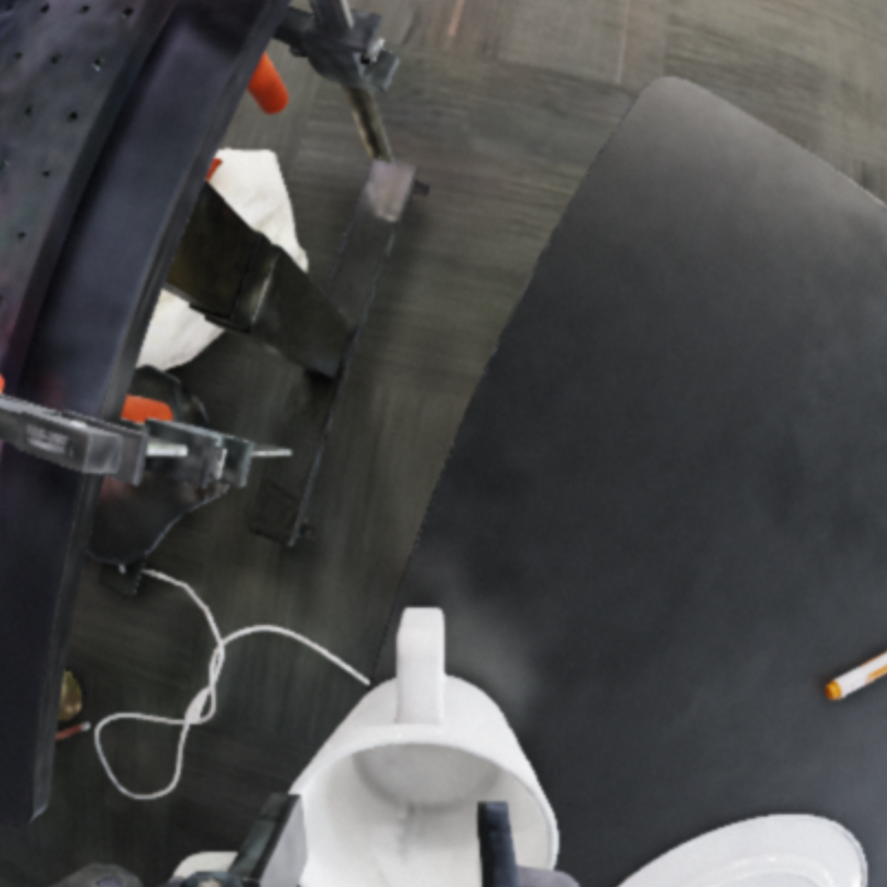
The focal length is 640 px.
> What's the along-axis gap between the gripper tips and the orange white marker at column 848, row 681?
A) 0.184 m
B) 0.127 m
B) 0.127 m
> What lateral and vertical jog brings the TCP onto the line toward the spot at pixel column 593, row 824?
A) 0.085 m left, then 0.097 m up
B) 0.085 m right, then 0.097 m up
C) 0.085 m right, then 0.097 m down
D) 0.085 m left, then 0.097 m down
C) 0.085 m right, then 0.097 m down
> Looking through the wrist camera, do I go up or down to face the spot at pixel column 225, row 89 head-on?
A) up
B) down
A) up
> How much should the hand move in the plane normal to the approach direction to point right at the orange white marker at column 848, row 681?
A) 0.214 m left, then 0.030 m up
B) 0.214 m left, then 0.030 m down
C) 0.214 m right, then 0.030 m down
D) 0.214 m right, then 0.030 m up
C) 0.214 m right, then 0.030 m down
